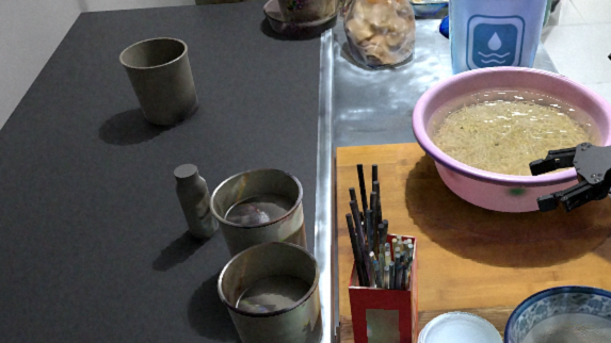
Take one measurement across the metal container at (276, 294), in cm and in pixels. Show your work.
Actual size ≈ 11.6 cm
Edges: (234, 324), (318, 283)
Size in pixels = √((318 − 234)² + (324 − 283)²) = 93 px
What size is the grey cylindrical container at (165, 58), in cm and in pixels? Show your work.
Actual size ≈ 17.2 cm
Edges: (150, 39), (167, 124)
Size in pixels = √((167 − 150)² + (124 − 39)²) = 87 px
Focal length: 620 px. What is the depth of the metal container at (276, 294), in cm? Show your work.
Distance = focal length × actual size / size in pixels = 620 × 11.6 / 93 = 77.3 cm
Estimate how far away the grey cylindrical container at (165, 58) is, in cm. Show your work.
Distance = focal length × actual size / size in pixels = 620 × 17.2 / 87 = 122.6 cm
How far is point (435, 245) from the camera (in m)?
1.000
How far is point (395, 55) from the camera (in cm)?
147.0
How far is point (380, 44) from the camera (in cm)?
146.1
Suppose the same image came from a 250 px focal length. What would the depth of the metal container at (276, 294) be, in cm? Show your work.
Distance = focal length × actual size / size in pixels = 250 × 11.6 / 93 = 31.2 cm
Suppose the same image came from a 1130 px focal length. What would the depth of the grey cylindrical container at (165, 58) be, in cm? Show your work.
Distance = focal length × actual size / size in pixels = 1130 × 17.2 / 87 = 223.4 cm
